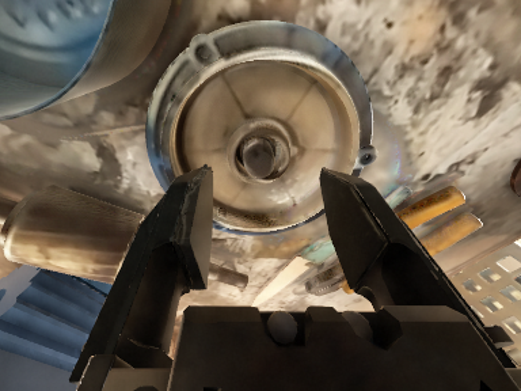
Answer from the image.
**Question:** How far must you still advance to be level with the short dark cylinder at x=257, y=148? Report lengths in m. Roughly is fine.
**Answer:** 0.01 metres

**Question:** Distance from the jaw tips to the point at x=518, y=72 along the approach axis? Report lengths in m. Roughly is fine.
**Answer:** 0.03 metres

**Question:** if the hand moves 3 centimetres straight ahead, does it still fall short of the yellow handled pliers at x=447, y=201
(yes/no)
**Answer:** no

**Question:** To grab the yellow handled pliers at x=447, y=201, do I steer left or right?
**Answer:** right

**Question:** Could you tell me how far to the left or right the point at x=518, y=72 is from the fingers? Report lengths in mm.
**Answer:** right: 128 millimetres

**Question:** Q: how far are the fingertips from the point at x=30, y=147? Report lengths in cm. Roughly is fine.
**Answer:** 14 centimetres

